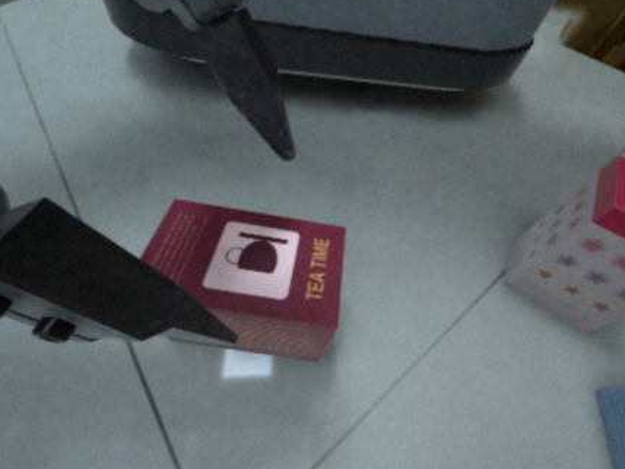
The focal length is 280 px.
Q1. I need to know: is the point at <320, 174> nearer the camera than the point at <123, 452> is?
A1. No

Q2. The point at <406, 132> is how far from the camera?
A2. Around 37.2 centimeters

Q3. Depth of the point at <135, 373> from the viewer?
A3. Around 18.9 centimeters

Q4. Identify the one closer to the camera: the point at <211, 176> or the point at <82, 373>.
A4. The point at <82, 373>

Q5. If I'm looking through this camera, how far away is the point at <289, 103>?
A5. Around 38.4 centimeters

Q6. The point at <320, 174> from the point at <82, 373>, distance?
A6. Around 24.8 centimeters

